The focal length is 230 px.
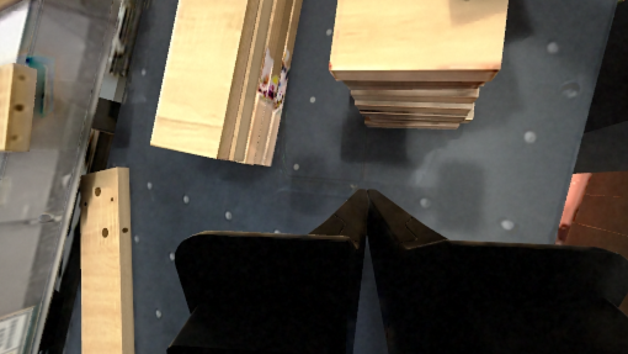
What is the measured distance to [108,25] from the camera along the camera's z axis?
36.2 cm

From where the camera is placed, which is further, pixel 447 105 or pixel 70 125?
pixel 70 125

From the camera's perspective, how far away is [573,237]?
0.681m

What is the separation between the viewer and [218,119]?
0.229 metres

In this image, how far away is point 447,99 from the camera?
0.150 m

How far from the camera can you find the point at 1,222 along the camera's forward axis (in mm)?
342

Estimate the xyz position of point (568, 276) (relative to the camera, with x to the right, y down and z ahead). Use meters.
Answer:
(0.040, 0.015, 0.031)

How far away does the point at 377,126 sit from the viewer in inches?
9.21

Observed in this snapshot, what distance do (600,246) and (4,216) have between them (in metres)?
1.249

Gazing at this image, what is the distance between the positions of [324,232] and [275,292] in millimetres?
24

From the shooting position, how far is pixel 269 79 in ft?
0.849

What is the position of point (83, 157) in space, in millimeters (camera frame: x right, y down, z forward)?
(-323, -31, 384)

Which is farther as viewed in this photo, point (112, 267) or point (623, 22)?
point (112, 267)

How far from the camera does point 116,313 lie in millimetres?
378

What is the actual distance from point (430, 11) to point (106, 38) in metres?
0.444

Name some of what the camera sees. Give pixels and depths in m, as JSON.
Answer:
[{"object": "stack board", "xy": [203, 72], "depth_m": 0.239}, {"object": "drilled light wood board", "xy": [115, 352], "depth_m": 0.376}]

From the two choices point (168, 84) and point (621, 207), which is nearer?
point (168, 84)

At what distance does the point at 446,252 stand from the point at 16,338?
1.910 feet
